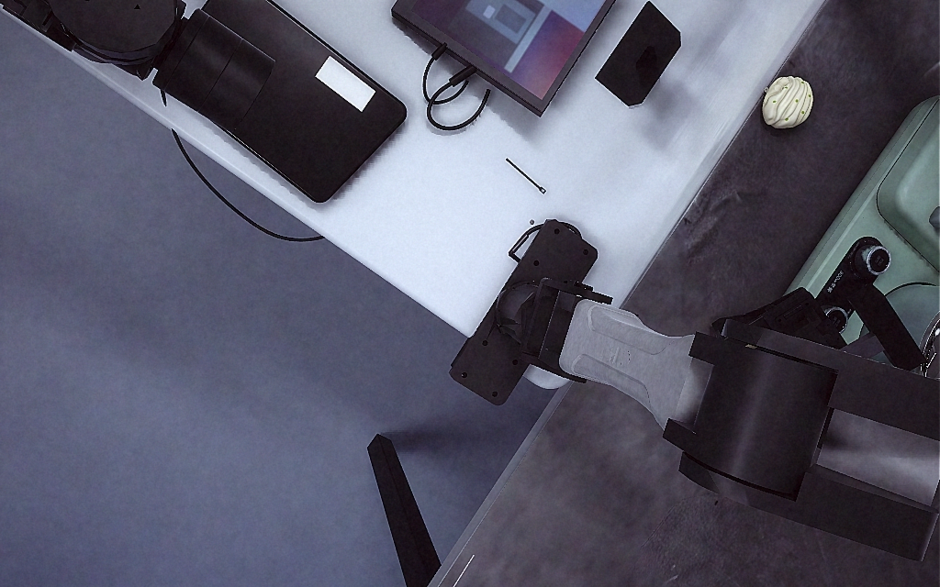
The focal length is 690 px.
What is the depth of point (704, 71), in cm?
77.0
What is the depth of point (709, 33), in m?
0.764
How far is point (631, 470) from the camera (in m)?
0.808
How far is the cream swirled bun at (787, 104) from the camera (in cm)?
77.3
